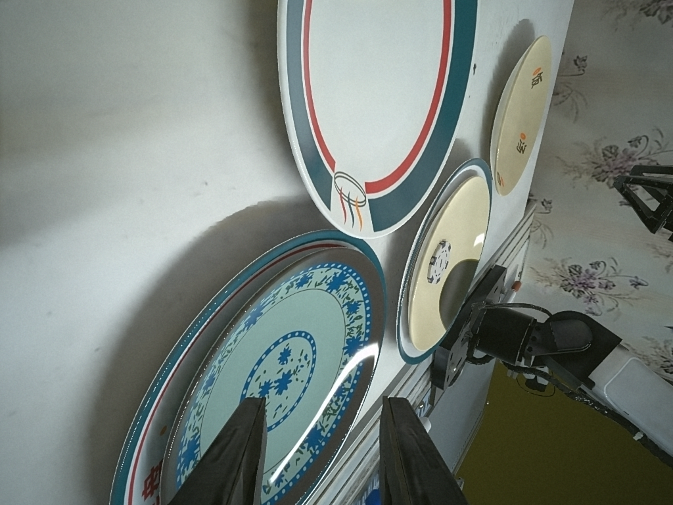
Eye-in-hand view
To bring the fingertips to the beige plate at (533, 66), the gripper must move 19.8 centimeters to the right, 2.7 centimeters up and 39.8 centimeters forward.
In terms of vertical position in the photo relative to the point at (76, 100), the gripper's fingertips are further down.
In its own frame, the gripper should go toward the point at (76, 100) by 6.6 centimeters to the left and 6.3 centimeters up.
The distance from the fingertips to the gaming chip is 27.2 centimeters.
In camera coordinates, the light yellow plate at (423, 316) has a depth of 36.7 centimeters.
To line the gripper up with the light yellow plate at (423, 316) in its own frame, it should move 7.6 centimeters to the right and 15.2 centimeters down.
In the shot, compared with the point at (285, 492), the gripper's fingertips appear higher.
